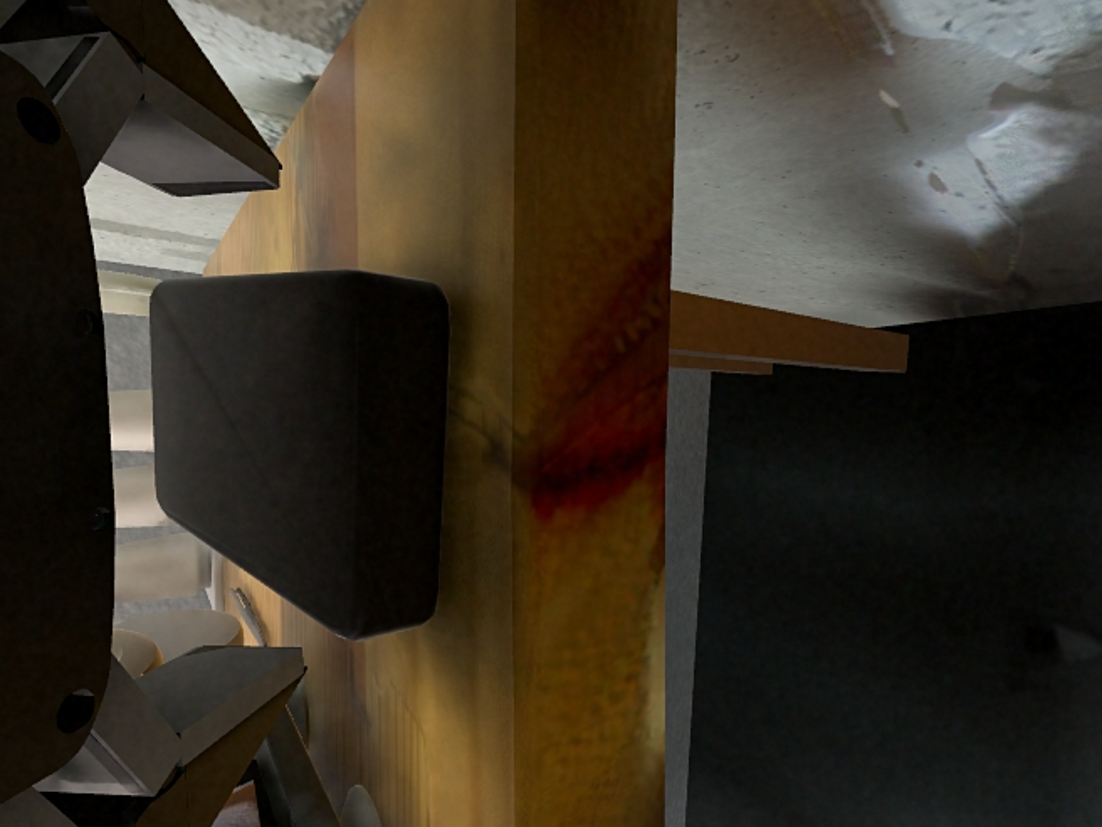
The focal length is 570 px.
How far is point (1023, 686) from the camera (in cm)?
69.6
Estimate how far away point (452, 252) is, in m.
0.124
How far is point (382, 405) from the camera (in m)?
0.115
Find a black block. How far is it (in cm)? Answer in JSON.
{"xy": [286, 437], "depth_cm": 13.5}
